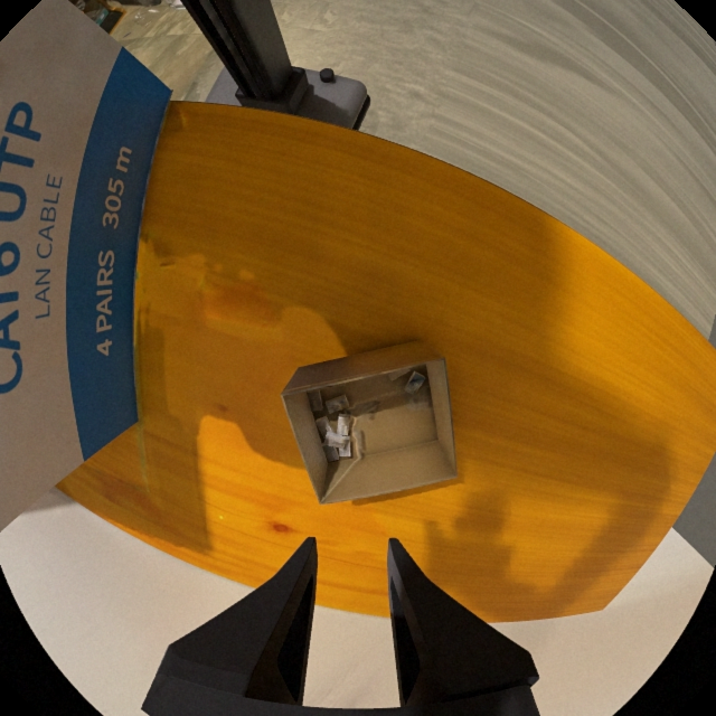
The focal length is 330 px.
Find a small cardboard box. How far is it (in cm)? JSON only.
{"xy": [391, 461], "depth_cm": 32.5}
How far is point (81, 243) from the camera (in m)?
0.207
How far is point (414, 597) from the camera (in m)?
0.067
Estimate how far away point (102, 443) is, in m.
0.269
